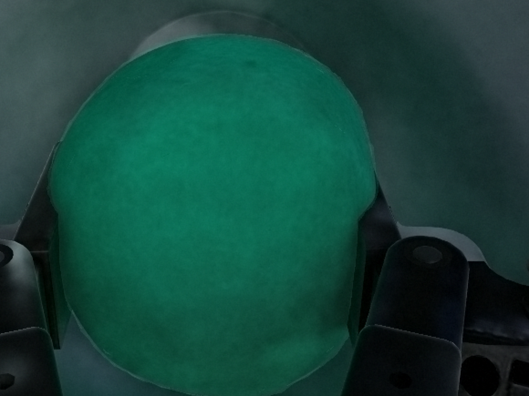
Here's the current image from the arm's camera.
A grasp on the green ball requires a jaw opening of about 2.0 inches.
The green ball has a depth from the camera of 4.7 inches.
